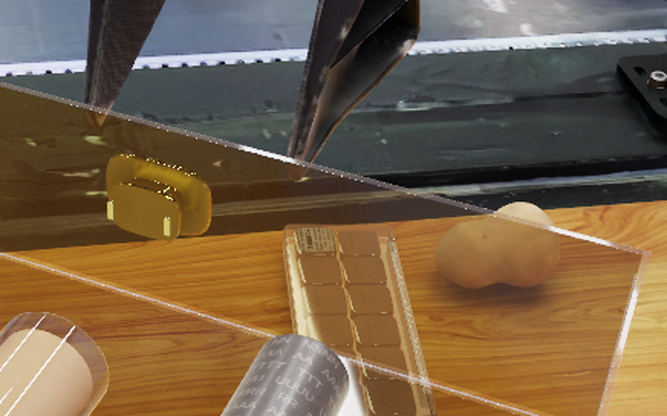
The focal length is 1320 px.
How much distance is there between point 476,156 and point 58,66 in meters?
0.243

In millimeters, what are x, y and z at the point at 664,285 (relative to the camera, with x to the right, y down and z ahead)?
(157, 37, 635)

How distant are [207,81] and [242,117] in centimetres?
4.1

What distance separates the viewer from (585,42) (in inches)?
32.21

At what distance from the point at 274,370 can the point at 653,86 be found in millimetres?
428

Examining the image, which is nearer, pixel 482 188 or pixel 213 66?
pixel 482 188

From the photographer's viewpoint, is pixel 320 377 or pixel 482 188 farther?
pixel 482 188

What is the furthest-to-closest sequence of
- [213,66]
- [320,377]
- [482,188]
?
[213,66]
[482,188]
[320,377]

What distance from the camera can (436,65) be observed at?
780 millimetres

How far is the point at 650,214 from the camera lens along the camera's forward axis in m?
0.681

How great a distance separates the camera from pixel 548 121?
2.441ft

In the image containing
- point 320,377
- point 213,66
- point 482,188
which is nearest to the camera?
point 320,377

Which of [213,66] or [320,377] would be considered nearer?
[320,377]

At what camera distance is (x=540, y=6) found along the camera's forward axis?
0.852m

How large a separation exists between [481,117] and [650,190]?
3.95 inches

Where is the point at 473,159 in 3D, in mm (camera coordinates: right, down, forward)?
(75, -26, 707)

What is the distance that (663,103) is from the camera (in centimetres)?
74.7

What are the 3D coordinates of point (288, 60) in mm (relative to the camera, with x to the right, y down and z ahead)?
(-27, -87, 773)

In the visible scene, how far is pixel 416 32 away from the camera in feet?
1.594

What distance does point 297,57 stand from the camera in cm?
77.7

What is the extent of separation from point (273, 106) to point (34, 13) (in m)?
0.175

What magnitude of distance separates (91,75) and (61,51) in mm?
309

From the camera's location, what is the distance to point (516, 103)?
29.83 inches
